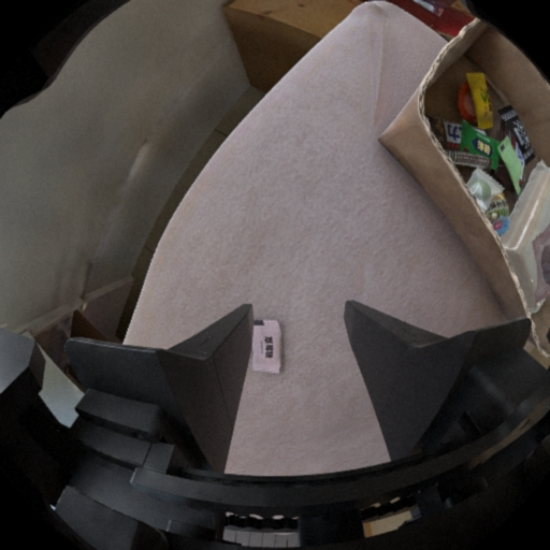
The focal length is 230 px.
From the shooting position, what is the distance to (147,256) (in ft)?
3.015

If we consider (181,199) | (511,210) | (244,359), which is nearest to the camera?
(244,359)

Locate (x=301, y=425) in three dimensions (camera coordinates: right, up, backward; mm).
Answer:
(27, -154, -202)

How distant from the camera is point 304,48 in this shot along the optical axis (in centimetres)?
36.2

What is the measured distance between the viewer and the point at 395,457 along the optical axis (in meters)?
0.053

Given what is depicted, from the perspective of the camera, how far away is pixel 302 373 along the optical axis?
18.2 centimetres

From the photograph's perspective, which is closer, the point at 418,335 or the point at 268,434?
the point at 418,335

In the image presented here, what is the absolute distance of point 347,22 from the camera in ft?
0.359

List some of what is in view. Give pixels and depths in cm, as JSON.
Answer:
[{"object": "pink candy", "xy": [265, 342], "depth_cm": 16.9}, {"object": "yellow candy", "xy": [485, 118], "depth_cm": 9.8}, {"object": "light green candy", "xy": [509, 155], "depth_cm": 9.7}]

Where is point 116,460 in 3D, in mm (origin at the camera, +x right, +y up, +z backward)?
(-33, -38, -29)

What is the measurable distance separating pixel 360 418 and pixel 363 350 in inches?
6.72

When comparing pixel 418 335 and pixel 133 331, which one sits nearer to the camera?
pixel 418 335

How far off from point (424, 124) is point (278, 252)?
118mm

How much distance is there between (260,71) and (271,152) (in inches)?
29.24

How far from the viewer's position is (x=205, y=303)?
0.168m

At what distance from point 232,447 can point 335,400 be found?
13.8 cm

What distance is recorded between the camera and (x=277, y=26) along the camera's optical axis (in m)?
0.311

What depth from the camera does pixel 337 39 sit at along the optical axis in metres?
0.113
